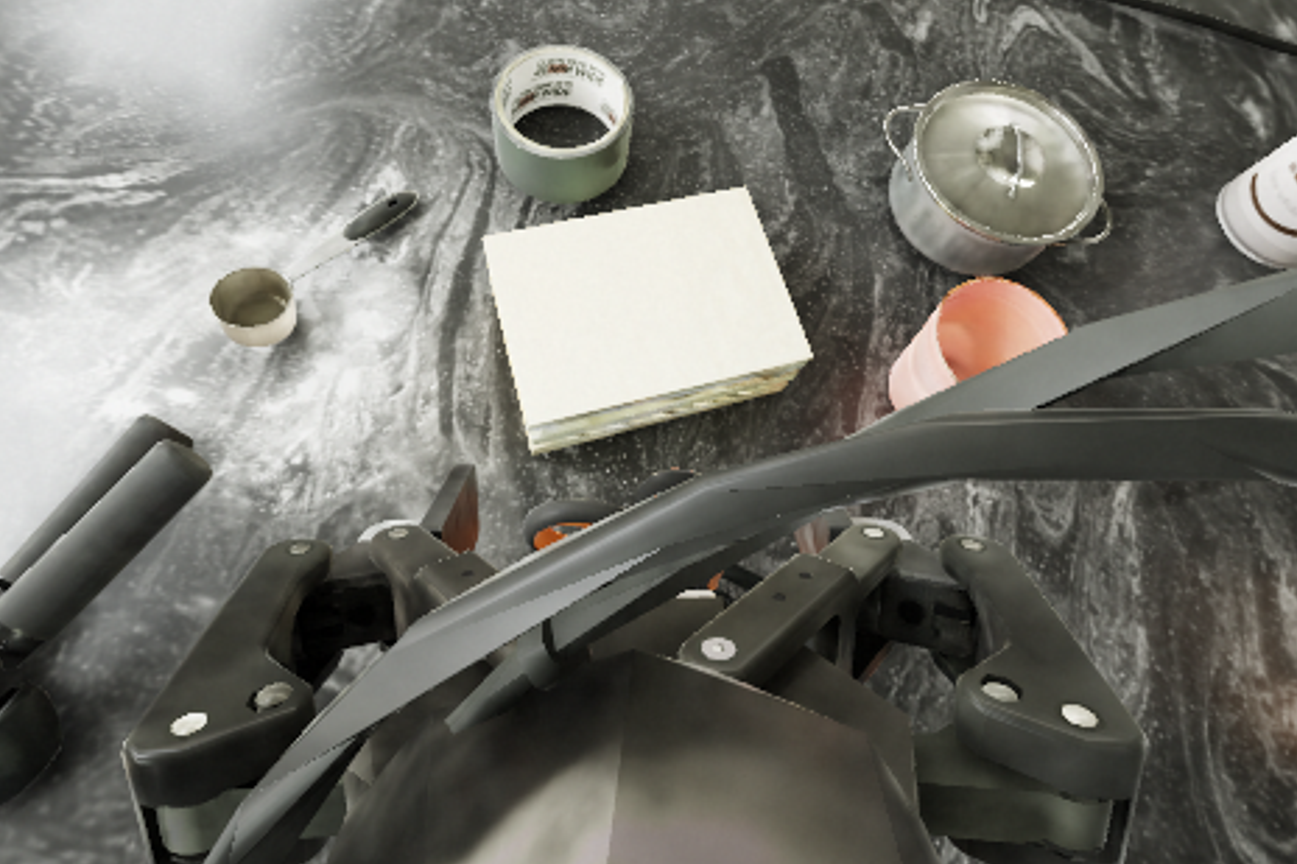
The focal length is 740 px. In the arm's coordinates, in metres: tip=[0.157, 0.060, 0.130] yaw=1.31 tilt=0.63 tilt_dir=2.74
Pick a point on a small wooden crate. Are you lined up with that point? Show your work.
Small wooden crate: at (616, 281)
Going straight down, the gripper lands at: (600, 558)
Offset right in the picture ≈ 0.003 m
Offset up in the picture ≈ 0.140 m
Picture right, in the arm's axes = (cos(yaw), sin(yaw)) = (cos(1.31), sin(1.31)) = (0.258, 0.966)
Picture up, in the arm's axes = (-sin(yaw), cos(yaw)) = (-0.966, 0.258)
Move = offset right × picture right + offset up × picture up = 0.003 × (0.258, 0.966) + 0.140 × (-0.966, 0.258) = (-0.134, 0.039) m
Target = tip + move = (0.157, 0.060) + (-0.134, 0.039) = (0.023, 0.099) m
Distance to move = √((-0.134)² + 0.039²) = 0.140 m
Lined up (within 0.02 m)? 0.140 ≥ 0.02, so no
